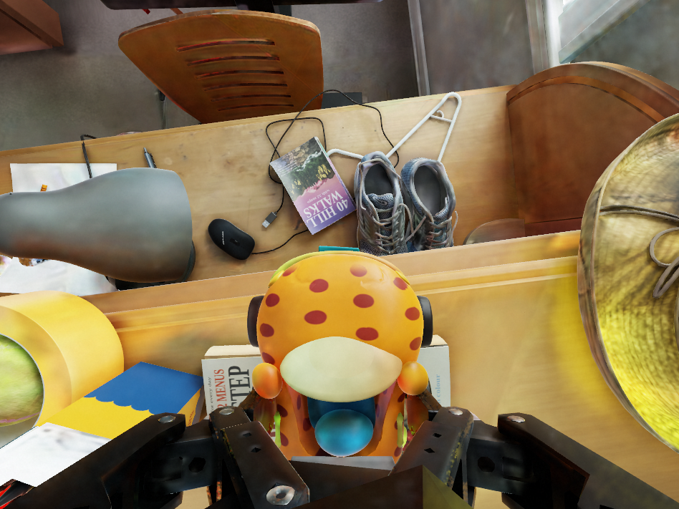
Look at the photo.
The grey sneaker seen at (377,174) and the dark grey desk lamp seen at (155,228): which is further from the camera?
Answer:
the grey sneaker
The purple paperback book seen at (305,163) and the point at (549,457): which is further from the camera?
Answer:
the purple paperback book seen at (305,163)
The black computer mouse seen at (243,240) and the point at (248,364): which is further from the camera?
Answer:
the black computer mouse seen at (243,240)
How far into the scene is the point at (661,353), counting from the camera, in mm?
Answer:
217 mm
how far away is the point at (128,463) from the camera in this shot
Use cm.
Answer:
8.1 cm
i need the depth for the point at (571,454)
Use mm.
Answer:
82 mm
